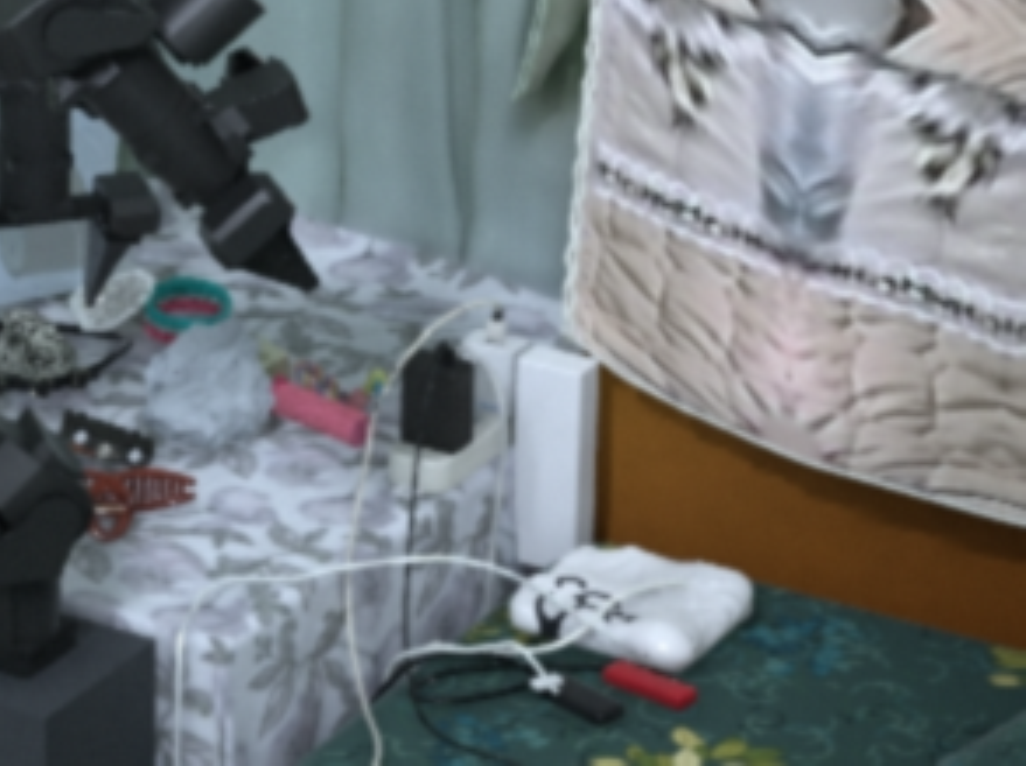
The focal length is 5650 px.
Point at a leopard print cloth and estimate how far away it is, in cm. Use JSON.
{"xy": [40, 348], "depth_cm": 426.9}
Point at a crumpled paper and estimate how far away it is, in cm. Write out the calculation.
Location: (201, 393)
Edge pixels: (161, 436), (258, 339)
Span in pixels = sqrt((258 - 161)^2 + (436 - 339)^2) = 137 px
True span: about 10.7 cm
Distance from the camera = focal length * true span / span in pixels = 5650 * 10.7 / 137 = 441.3 cm
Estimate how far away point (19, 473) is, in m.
3.789
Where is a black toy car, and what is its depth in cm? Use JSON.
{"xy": [96, 438], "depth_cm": 413.5}
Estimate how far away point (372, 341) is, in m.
4.365
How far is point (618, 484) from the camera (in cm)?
420.3
